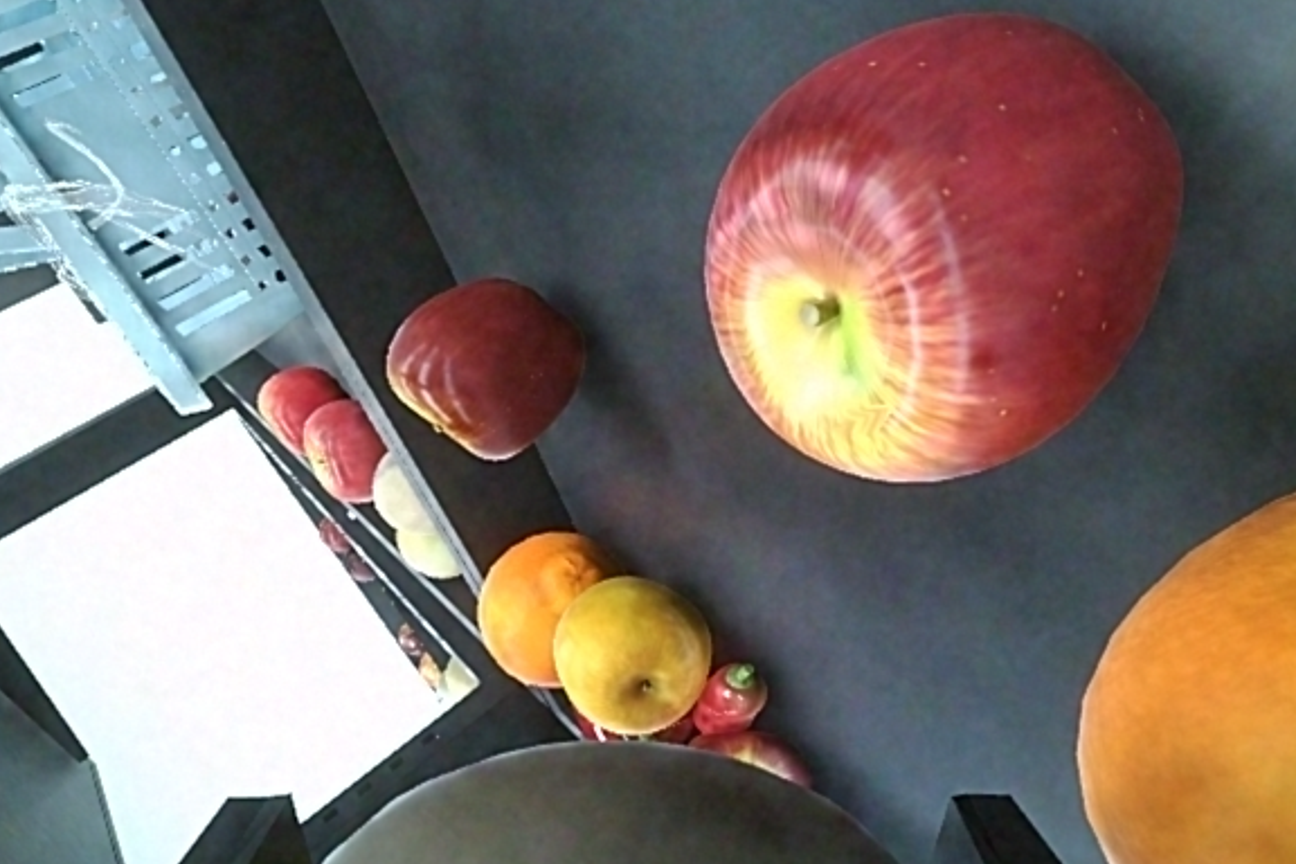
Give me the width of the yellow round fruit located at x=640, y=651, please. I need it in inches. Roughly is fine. ~3in.
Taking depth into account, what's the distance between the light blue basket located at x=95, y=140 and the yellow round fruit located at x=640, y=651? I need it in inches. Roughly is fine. ~16in.
